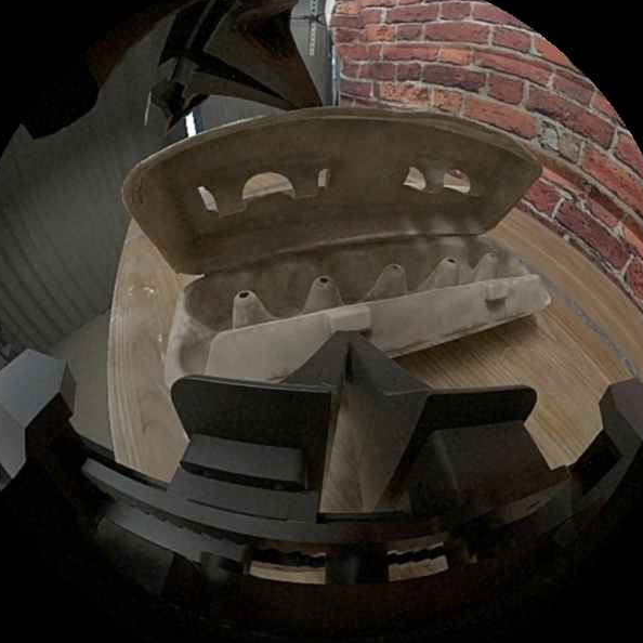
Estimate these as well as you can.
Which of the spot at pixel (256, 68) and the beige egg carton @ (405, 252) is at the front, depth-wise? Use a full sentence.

Weighing the spot at pixel (256, 68) against the beige egg carton @ (405, 252) for camera distance, the nearer is the spot at pixel (256, 68).

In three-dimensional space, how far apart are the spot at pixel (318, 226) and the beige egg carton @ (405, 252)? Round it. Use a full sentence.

The beige egg carton @ (405, 252) lies at a distance from the spot at pixel (318, 226) of about 8 cm.

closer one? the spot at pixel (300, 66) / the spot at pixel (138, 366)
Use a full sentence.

The spot at pixel (300, 66) and the spot at pixel (138, 366) differ in depth, and the closer of them is the spot at pixel (300, 66).

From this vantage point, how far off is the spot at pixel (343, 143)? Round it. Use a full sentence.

By my estimate, the spot at pixel (343, 143) is 13 cm from the camera.

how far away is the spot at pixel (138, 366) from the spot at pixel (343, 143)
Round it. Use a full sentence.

The estimated distance from the spot at pixel (138, 366) to the spot at pixel (343, 143) is 22 cm.

